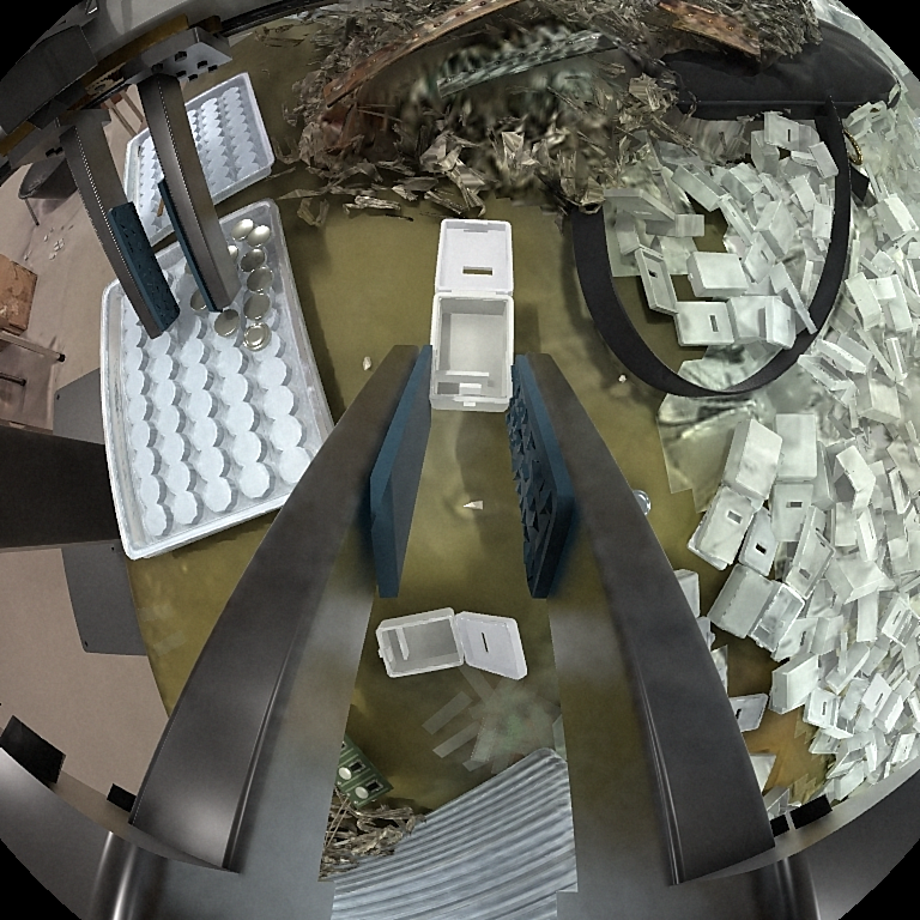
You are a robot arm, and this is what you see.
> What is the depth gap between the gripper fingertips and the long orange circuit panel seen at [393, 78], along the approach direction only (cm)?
~9.4 cm
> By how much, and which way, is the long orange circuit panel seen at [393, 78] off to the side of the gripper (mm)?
left: 33 mm
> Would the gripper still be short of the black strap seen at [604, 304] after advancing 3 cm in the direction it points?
yes
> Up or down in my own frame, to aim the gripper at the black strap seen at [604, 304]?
up
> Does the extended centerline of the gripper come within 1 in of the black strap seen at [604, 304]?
no
